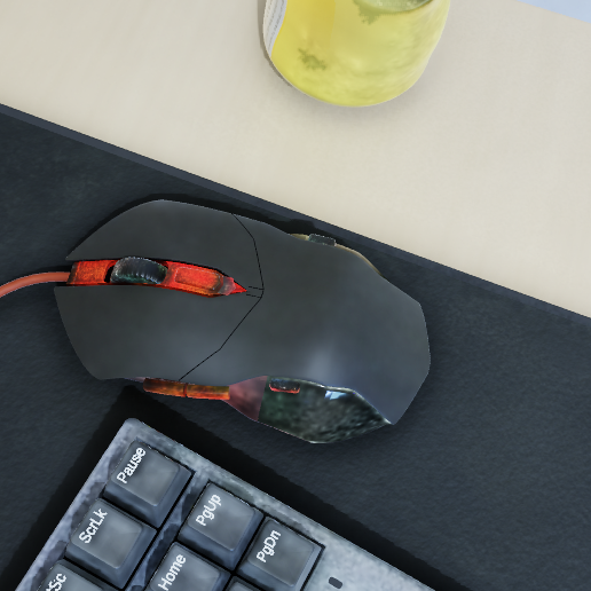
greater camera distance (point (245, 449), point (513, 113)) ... point (513, 113)
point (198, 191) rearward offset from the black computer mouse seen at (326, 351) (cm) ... 6.3
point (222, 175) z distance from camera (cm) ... 35.2
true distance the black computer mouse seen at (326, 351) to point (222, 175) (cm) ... 10.0
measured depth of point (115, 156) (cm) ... 34.6
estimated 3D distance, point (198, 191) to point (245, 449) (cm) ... 9.7
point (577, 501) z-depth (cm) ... 30.7
